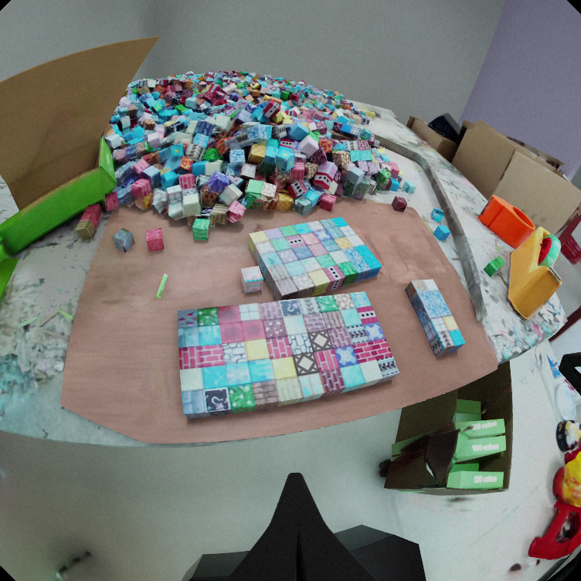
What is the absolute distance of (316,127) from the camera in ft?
1.560

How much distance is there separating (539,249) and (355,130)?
438 millimetres

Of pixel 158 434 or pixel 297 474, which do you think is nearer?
pixel 297 474

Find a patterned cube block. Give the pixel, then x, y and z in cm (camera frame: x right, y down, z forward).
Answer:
[319,255], at (3.5, -4.2, 33.0)

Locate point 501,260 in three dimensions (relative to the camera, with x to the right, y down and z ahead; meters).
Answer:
(0.408, -0.056, 0.422)

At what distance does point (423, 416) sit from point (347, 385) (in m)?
0.697

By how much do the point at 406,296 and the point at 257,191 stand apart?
24.3cm

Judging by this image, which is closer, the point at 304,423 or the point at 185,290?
the point at 304,423

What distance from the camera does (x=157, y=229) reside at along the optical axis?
313 mm

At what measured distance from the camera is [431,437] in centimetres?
42.5

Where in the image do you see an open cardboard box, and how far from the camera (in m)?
[60, 137], 0.227 m

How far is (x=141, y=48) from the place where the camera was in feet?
0.487

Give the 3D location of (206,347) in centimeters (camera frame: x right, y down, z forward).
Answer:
(-7.5, 5.1, 23.6)

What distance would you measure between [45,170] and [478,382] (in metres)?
1.330

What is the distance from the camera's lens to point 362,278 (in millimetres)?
340

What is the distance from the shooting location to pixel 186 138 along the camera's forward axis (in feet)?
1.147

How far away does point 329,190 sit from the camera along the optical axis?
16.27 inches

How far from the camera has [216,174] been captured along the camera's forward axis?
325 mm

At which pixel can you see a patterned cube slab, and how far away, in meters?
(241, 372), 0.227 meters
